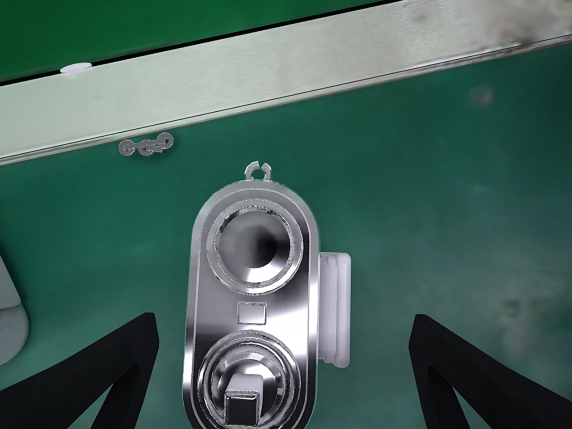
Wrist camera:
What's the depth to the surface at (243, 180)?
Answer:
98 mm
to get to the surface at (162, 135), which way does the gripper go and how far on each axis
Answer:
left: 64 mm; up: 42 mm; forward: 90 mm
Please report the distance between the lens and the surface at (5, 355).
Answer:
159 mm
Q: lateral offset of the surface at (243, 180) from the end effector's fingertips.
Answer:
left: 11 mm
How much left-right adjustment before the fingers are lined up with the surface at (5, 355)?
Answer:
left: 128 mm
